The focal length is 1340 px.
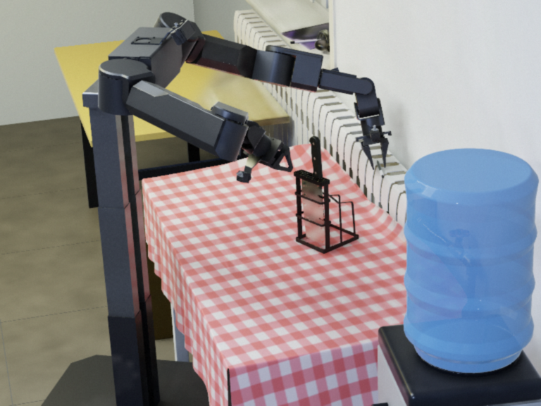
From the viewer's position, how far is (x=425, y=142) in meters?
3.69

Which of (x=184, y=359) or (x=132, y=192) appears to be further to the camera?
(x=184, y=359)

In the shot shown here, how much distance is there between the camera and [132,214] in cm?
364.6

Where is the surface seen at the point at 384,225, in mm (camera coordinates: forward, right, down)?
(3761, 322, 62)

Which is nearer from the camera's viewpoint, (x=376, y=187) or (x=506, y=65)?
(x=506, y=65)

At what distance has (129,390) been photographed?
3.76 m

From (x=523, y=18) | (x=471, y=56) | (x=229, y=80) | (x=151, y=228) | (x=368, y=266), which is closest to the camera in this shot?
(x=523, y=18)

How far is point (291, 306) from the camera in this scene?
132.22 inches

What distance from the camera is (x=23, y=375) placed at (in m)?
4.57

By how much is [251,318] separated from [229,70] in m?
0.77

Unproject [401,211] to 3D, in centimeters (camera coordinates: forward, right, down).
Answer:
(367.9, 36.0, 2.2)

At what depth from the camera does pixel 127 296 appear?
11.948ft

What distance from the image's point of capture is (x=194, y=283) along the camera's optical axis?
3.50 meters

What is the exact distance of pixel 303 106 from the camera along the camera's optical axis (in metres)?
4.58

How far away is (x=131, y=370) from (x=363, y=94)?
1016 mm

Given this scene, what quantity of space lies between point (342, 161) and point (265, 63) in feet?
1.75

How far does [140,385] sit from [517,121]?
4.434 feet
